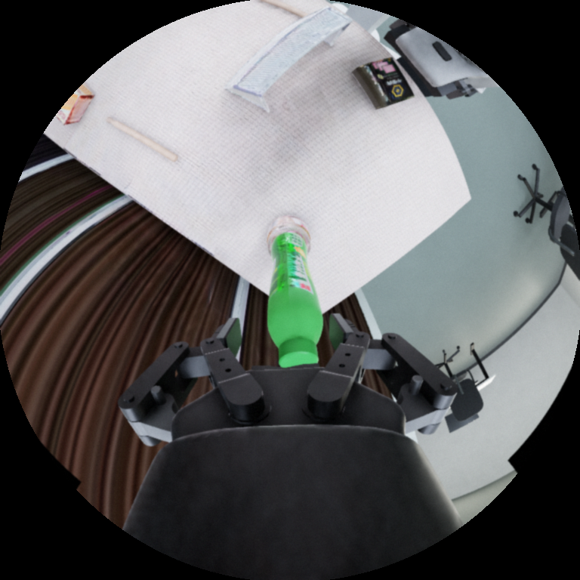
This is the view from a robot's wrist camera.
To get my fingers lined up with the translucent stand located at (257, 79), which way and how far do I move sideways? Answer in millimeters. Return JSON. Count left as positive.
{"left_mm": 35}
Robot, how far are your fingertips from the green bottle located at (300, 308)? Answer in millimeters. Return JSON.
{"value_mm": 57}
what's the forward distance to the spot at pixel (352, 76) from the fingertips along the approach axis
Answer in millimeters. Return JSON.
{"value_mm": 147}
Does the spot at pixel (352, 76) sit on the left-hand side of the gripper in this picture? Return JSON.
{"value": false}
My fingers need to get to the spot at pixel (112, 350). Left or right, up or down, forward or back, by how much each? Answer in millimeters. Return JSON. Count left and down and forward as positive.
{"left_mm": 282, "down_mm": 84, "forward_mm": 65}
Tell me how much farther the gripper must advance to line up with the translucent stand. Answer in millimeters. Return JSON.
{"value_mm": 66}
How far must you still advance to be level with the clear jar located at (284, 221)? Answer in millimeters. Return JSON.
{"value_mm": 242}
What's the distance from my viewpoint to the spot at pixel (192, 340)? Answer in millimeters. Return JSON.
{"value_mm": 406}
